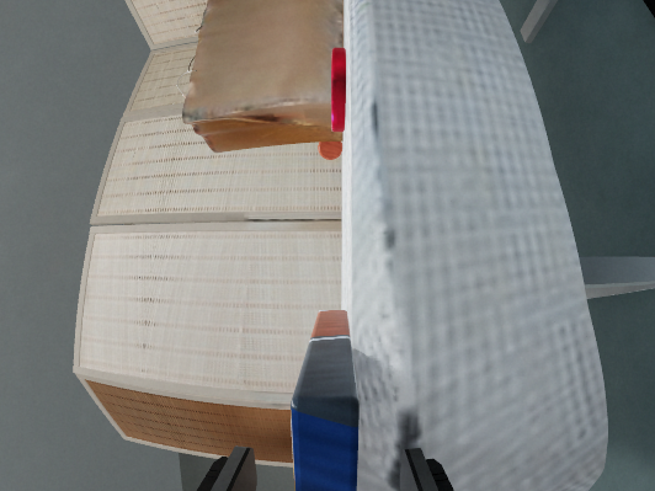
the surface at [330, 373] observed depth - 124 millimetres.
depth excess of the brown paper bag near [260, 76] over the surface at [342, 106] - 183 millimetres.
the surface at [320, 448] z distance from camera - 99 millimetres.
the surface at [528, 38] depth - 978 millimetres.
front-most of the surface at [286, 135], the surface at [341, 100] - The surface at [341, 100].
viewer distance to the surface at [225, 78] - 498 millimetres.
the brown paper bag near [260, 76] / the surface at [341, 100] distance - 256 millimetres.
